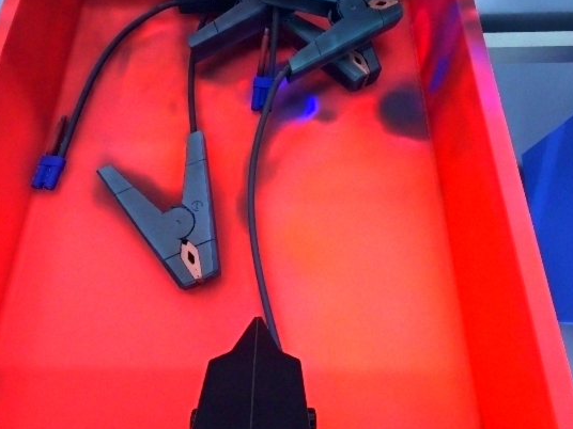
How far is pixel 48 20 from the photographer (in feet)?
0.94

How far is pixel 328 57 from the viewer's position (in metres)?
0.28

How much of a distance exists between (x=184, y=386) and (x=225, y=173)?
0.529 ft

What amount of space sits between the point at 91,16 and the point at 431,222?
1.238 ft

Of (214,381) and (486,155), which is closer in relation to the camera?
(214,381)

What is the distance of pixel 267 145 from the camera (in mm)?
294

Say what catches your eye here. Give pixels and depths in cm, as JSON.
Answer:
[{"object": "black clamp", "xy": [370, 19], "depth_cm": 28.8}]

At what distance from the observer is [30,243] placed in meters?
0.26

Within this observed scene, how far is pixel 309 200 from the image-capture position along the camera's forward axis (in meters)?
0.28

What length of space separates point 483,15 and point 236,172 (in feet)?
3.75

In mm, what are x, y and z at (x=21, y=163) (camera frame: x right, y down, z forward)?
(-207, -40, 257)

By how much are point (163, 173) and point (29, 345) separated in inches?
6.15

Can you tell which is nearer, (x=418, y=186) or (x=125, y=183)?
(x=125, y=183)

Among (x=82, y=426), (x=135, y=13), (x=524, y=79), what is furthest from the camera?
(x=524, y=79)

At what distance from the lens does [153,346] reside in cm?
23.8

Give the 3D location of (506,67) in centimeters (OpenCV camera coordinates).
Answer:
(61.3, -41.3, 99.6)

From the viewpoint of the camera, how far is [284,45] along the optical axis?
1.086 feet

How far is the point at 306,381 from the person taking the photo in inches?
9.32
